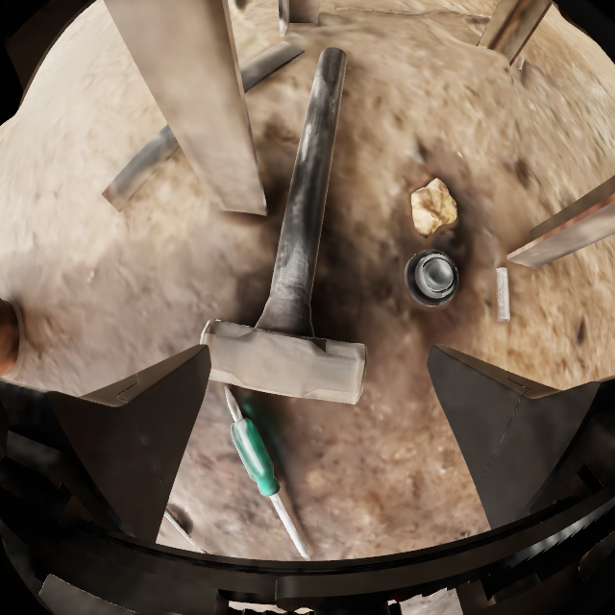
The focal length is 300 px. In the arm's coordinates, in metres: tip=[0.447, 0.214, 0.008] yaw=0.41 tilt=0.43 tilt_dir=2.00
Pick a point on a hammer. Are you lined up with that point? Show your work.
Hammer: pixel (294, 345)
Where the gripper would land: (315, 349)
Error right in the picture ~ -0.012 m
Error up in the picture ~ 0.002 m
Picture right, in the arm's axes = (cos(yaw), sin(yaw)) = (cos(0.41), sin(0.41)) = (0.917, 0.399)
Picture up, in the arm's axes = (-sin(yaw), cos(yaw)) = (-0.399, 0.917)
Move = error right * picture right + error up * picture up = -0.012 * (0.917, 0.399) + 0.002 * (-0.399, 0.917) = (-0.012, -0.003) m
Goal = tip + move = (0.447, 0.214) + (-0.012, -0.003) = (0.435, 0.211) m
Length of the move = sqrt((-0.012)**2 + (-0.003)**2) = 0.012 m
Lined up (within 0.02 m)? 0.012 < 0.02, so yes
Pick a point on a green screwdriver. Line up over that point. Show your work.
Green screwdriver: pixel (249, 447)
Where the gripper would land: (315, 349)
Error right in the picture ~ -0.043 m
Error up in the picture ~ -0.070 m
Picture right, in the arm's axes = (cos(yaw), sin(yaw)) = (cos(0.41), sin(0.41)) = (0.917, 0.399)
Picture up, in the arm's axes = (-sin(yaw), cos(yaw)) = (-0.399, 0.917)
Move = error right * picture right + error up * picture up = -0.043 * (0.917, 0.399) + (-0.070) * (-0.399, 0.917) = (-0.012, -0.081) m
Goal = tip + move = (0.447, 0.214) + (-0.012, -0.081) = (0.435, 0.133) m
Length of the move = sqrt((-0.012)**2 + (-0.081)**2) = 0.082 m
Lined up before the move (within 0.02 m)? 0.082 >= 0.02, so no
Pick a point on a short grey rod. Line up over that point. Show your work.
Short grey rod: pixel (504, 297)
Where the gripper would land: (315, 349)
Error right in the picture ~ 0.152 m
Error up in the picture ~ 0.035 m
Picture right, in the arm's axes = (cos(yaw), sin(yaw)) = (cos(0.41), sin(0.41)) = (0.917, 0.399)
Picture up, in the arm's axes = (-sin(yaw), cos(yaw)) = (-0.399, 0.917)
Move = error right * picture right + error up * picture up = 0.152 * (0.917, 0.399) + 0.035 * (-0.399, 0.917) = (0.125, 0.093) m
Goal = tip + move = (0.447, 0.214) + (0.125, 0.093) = (0.572, 0.307) m
Length of the move = sqrt(0.125**2 + 0.093**2) = 0.156 m
Lined up before the move (within 0.02 m)? 0.156 >= 0.02, so no
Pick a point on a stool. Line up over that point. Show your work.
Stool: pixel (213, 107)
Where the gripper would land: (315, 349)
Error right in the picture ~ -0.045 m
Error up in the picture ~ 0.100 m
Picture right, in the arm's axes = (cos(yaw), sin(yaw)) = (cos(0.41), sin(0.41)) = (0.917, 0.399)
Picture up, in the arm's axes = (-sin(yaw), cos(yaw)) = (-0.399, 0.917)
Move = error right * picture right + error up * picture up = -0.045 * (0.917, 0.399) + 0.100 * (-0.399, 0.917) = (-0.081, 0.074) m
Goal = tip + move = (0.447, 0.214) + (-0.081, 0.074) = (0.366, 0.288) m
Length of the move = sqrt((-0.081)**2 + 0.074**2) = 0.110 m
Lined up before the move (within 0.02 m)? 0.110 >= 0.02, so no
